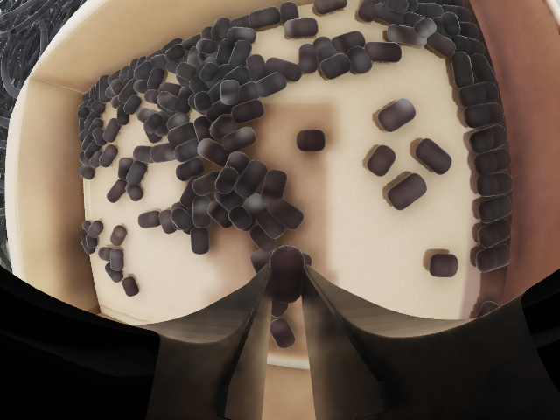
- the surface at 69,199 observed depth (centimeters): 25.1
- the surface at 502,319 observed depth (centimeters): 1.1
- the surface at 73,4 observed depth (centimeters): 26.4
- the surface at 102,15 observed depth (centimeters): 13.9
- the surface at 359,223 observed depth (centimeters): 17.4
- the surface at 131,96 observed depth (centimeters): 21.7
